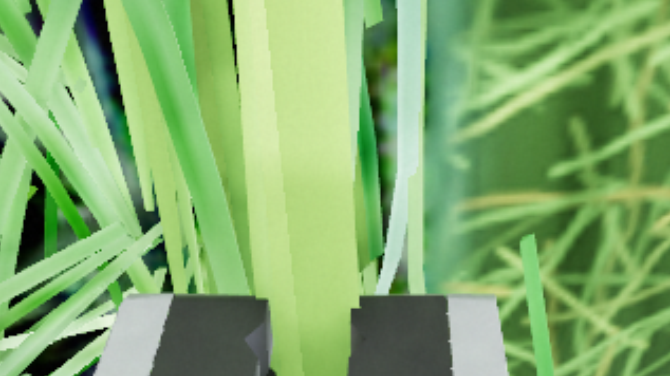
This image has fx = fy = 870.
In this picture, how far from the camera is point <440, 123>? -> Approximately 18.3 cm
From this vantage point, how far off is point <98, 79>? -> Approximately 18.4 cm
am i right that point <592, 45> is further from camera than point <389, 315>
Return a boolean. -> True
What's the depth of point <643, 262> in this frame? -> Approximately 21.3 cm
Where along the depth axis is point <258, 70>, counting from the camera? -> Approximately 7.3 cm
Depth reading at point <43, 271>? -> Approximately 20.0 cm
Give the 3D distance separating point <98, 79> and point <389, 315>. -> Approximately 11.8 cm
